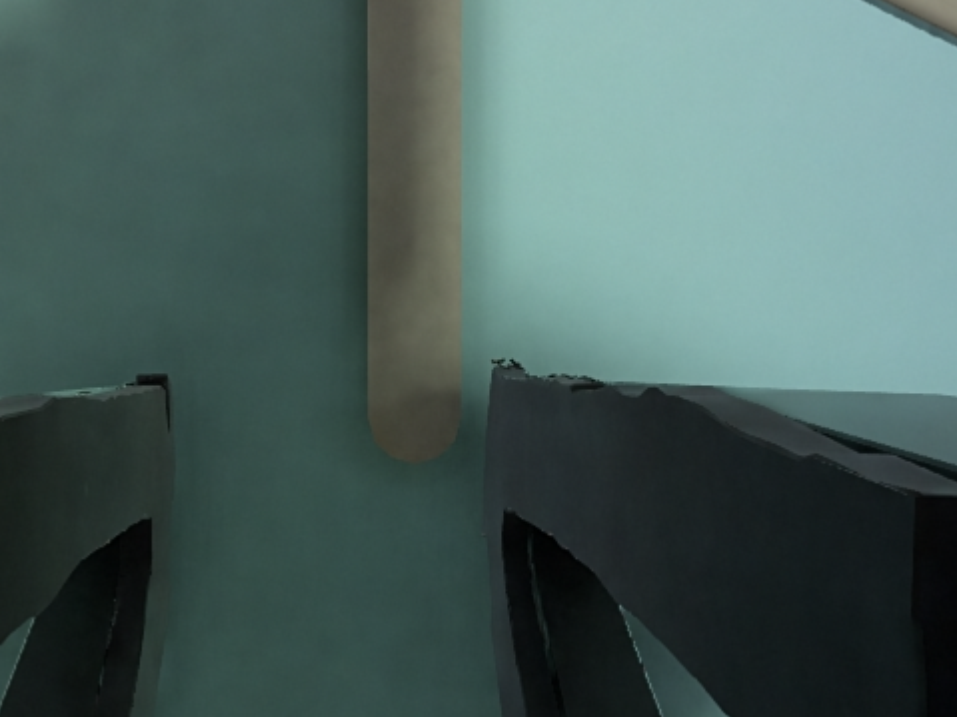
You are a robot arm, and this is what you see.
Could you tell me the side and height adjustment to line the gripper up with the spot at pixel (890, 18)?
Just 5.8 cm right and 3.2 cm up.
Gripper needs to face the spot at pixel (590, 98). What's the shift across and up/down?
2.7 cm right and 2.4 cm up should do it.
Need to align with the spot at pixel (738, 322): what's my horizontal and vertical correction?
Jog 4.3 cm right and 0.2 cm up.
Advance the TCP 7 cm along its approach direction: would it remain short of the spot at pixel (590, 98)?
No
Determine the axial distance between the fingertips and the spot at pixel (890, 18).
3.3 cm more.
